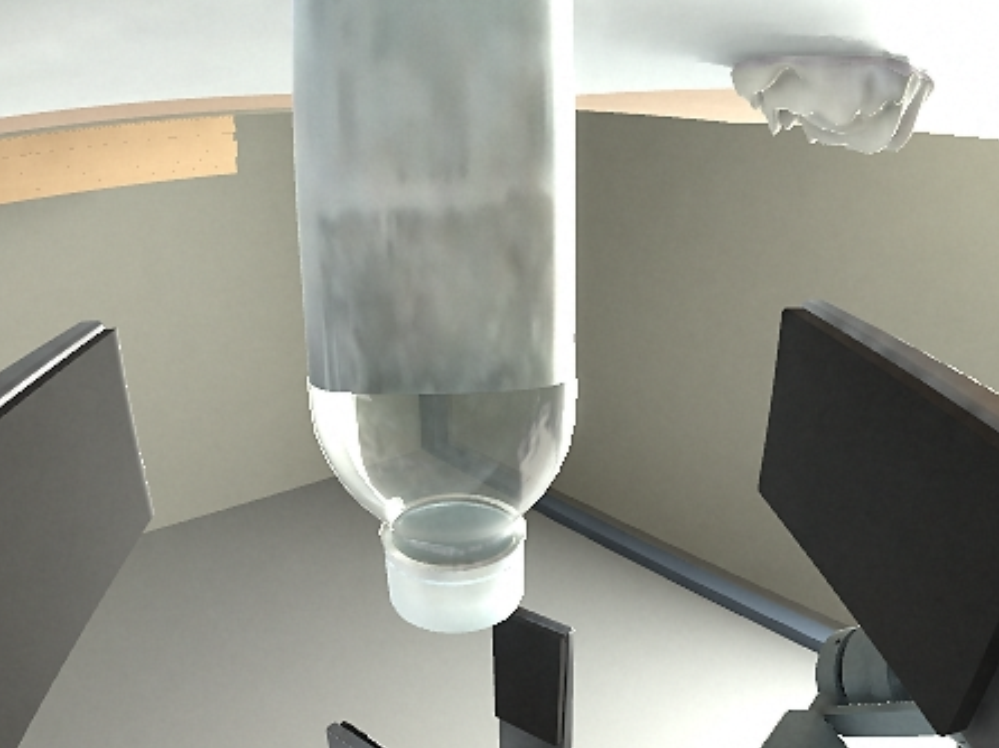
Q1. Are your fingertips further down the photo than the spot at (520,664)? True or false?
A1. false

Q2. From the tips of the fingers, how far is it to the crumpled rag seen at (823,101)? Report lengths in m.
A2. 0.407

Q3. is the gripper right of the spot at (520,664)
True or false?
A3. false

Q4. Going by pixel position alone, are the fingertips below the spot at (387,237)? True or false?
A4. true

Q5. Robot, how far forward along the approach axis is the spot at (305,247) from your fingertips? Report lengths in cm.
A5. 6.0

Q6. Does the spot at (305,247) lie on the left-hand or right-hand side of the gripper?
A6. left

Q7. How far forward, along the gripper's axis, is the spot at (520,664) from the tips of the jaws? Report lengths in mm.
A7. 99

